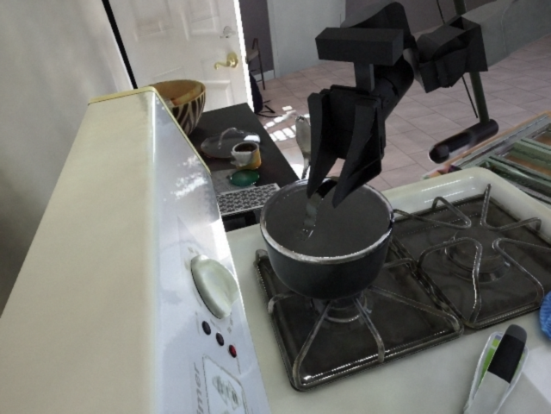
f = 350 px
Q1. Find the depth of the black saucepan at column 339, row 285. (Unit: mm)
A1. approx. 409 mm

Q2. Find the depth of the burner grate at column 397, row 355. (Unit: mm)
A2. approx. 410 mm

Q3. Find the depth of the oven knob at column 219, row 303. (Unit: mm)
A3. approx. 242 mm

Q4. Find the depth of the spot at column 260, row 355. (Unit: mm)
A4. approx. 437 mm

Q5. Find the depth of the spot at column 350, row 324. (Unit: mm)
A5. approx. 473 mm

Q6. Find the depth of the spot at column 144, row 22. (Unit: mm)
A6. approx. 1695 mm

